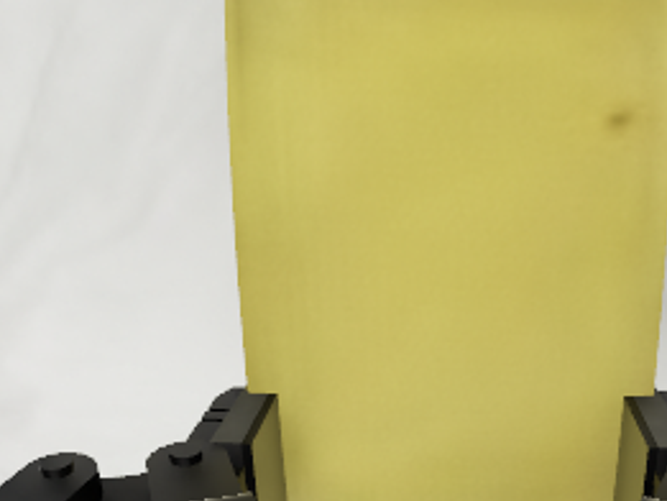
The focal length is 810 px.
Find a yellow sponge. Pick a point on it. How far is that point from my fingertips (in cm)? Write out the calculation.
Where the fingertips would meet: at (451, 416), depth ≈ 15.2 cm
Yellow sponge: at (527, 315), depth ≈ 13.0 cm
Ahead = object depth - fingertip depth = 13.0 - 15.2 = -2.2 cm
Right of the fingertips ≈ 1.2 cm
Down from the fingertips ≈ -2.0 cm
Total distance = sqrt(ahead^2 + right^2 + down^2) = sqrt((-2.2)^2 + 1.2^2 + (-2.0)^2) = 3.2 cm
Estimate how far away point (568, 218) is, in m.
0.125
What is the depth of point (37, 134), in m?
0.239
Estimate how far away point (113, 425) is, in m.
0.267
